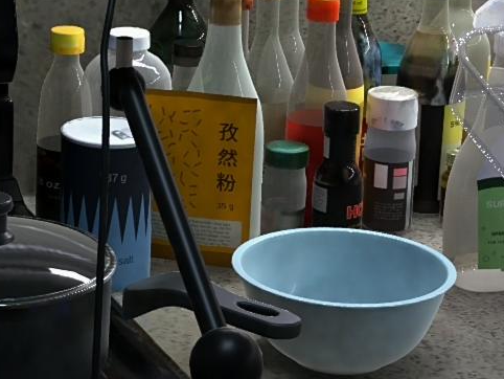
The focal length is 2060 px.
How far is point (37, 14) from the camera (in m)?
2.08
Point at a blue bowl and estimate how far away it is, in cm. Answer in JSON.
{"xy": [379, 287], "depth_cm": 178.8}
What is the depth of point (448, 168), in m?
2.05
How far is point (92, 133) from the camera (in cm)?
187.8
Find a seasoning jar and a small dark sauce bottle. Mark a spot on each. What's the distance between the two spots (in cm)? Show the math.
Seasoning jar: pixel (388, 156), depth ~ 201.2 cm
Small dark sauce bottle: pixel (335, 176), depth ~ 189.9 cm
Difference across the image ~ 7.0 cm
Depth difference = 201.2 - 189.9 = 11.3 cm
Straight-line distance = sqrt(difference across the image**2 + depth difference**2) = sqrt(7.0**2 + 11.3**2) = 13.3 cm
